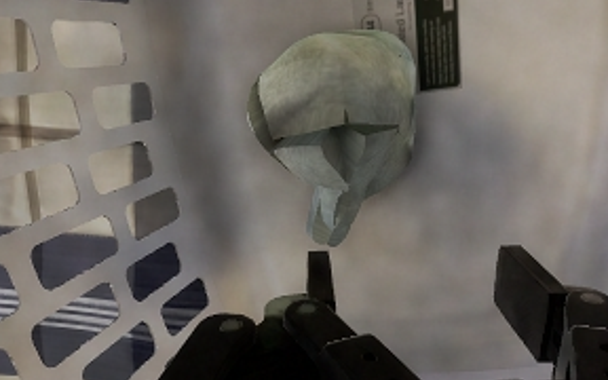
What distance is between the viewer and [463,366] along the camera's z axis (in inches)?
13.94

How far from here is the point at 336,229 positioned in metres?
0.291

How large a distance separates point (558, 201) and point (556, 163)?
2.5 centimetres

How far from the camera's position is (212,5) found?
33.7 cm

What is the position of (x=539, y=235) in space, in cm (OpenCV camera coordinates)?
(15.7, 3.2, 33.1)

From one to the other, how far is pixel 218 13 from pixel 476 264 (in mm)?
233

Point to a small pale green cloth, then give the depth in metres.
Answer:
(355, 144), 0.273 metres

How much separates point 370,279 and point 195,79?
180 millimetres

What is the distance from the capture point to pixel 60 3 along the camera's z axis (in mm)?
271

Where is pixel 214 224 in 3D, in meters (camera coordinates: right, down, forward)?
(-0.062, 0.028, 0.370)

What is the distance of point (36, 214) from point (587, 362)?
1.399ft

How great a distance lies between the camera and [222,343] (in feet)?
0.360

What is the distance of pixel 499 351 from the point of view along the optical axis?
1.162ft

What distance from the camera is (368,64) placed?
27.5cm

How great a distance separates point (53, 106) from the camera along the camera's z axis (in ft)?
1.308
